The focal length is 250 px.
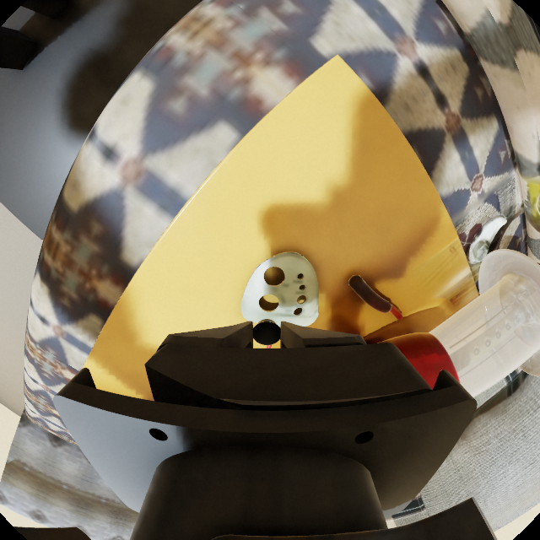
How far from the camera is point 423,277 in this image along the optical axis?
0.204 meters

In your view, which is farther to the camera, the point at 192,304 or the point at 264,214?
the point at 192,304

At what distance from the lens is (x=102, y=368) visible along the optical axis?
0.218m

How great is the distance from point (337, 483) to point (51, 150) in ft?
1.507

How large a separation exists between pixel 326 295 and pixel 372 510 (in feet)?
0.573

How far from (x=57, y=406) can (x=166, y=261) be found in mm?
134

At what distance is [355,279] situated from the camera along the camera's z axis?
7.22 inches

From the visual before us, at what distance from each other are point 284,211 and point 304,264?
4.0 centimetres

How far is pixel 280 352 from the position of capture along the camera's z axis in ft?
0.204

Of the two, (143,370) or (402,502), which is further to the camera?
(143,370)

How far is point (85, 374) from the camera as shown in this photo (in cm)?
4.8

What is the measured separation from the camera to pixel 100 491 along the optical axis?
1.189 feet

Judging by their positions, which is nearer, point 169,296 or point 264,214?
point 264,214

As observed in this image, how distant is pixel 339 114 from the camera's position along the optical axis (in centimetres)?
12.8

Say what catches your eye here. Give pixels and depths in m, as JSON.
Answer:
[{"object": "white plastic plate", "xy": [284, 313], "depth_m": 0.186}]

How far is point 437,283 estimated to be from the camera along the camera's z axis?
0.695 feet

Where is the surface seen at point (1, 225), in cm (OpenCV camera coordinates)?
(-89.8, -14.8, 47.7)

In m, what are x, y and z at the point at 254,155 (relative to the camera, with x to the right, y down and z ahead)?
(-0.009, -0.068, 0.137)
